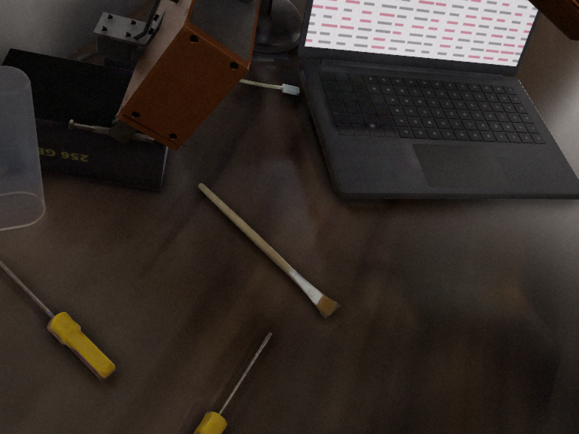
In this image, the depth of the wooden paint brush at pixel column 322, row 304 is roughly 19.7 in.
Seen from the camera, the spot at pixel column 303, row 238 lies at a depth of 21.7 in.
The distance from the camera to the white cable at pixel column 294, row 91 is 27.1 in.
Of the yellow screwdriver at pixel column 213, row 421 and the spot at pixel column 567, row 78, the one with the larger depth is the spot at pixel column 567, row 78.
Depth comparison of the spot at pixel column 578, row 203 and the spot at pixel column 566, row 433: the farther is the spot at pixel column 578, row 203.
The spot at pixel column 520, row 362 appears at a camera distance of 20.5 in.
From the viewpoint of this photo, the spot at pixel column 240, row 259 is 20.4 in away.
From the look of it, the spot at pixel column 300, row 289 is 20.2 in from the camera.
